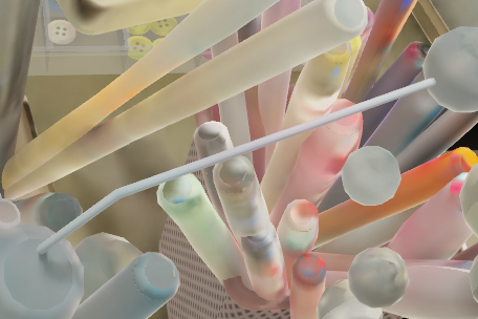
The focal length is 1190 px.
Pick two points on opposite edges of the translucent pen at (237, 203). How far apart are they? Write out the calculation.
True span ~ 1.1 cm
Edge pixels: (223, 208), (263, 195)
Span in the image = sqrt((263 - 223)**2 + (208 - 195)**2) = 42 px
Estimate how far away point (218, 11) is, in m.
0.229
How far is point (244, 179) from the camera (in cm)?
27.8
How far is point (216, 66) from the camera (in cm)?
24.4
